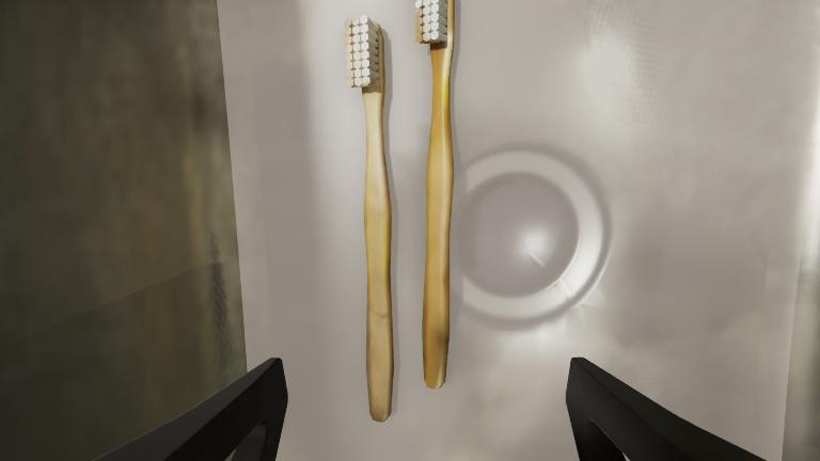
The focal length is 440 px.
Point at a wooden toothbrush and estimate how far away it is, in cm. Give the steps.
Location: (361, 59)
Edges: (363, 14), (381, 422)
Apparent span = √((381 − 363)² + (422 − 14)²) = 408 px
Actual span ≈ 18.6 cm
Distance from the camera = focal length × actual span / apparent span = 440 × 18.6 / 408 = 20.1 cm
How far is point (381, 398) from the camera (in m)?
0.215
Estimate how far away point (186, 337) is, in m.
0.191
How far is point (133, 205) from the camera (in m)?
0.161
